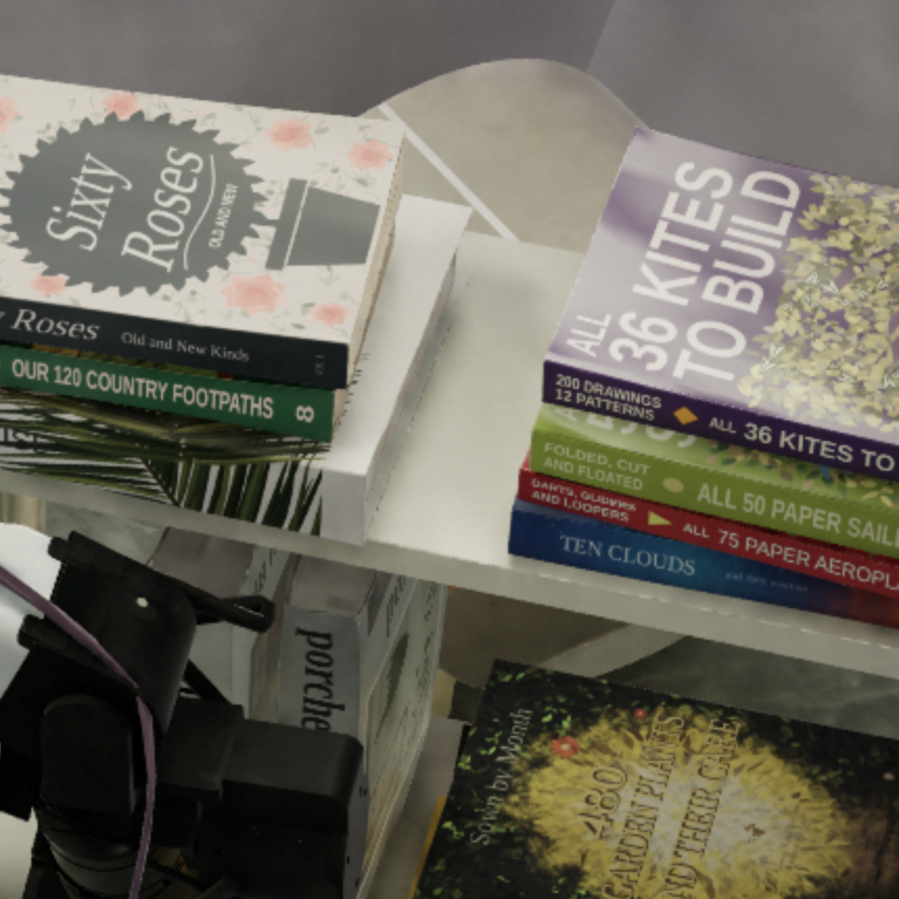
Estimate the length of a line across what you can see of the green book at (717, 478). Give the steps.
Real span ≈ 2.8 cm
Opposite edges: (710, 513), (726, 443)
Span in pixels = √((726 − 710)² + (513 − 443)²) = 72 px
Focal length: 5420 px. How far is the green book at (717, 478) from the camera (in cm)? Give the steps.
Depth = focal length × real span ÷ span in pixels = 5420 × 2.8 ÷ 72 = 210.8 cm
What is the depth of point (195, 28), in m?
2.633
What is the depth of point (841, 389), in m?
2.063
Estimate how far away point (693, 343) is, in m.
2.080
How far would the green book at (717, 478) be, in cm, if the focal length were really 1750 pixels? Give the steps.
Depth = focal length × real span ÷ span in pixels = 1750 × 2.8 ÷ 72 = 68.1 cm
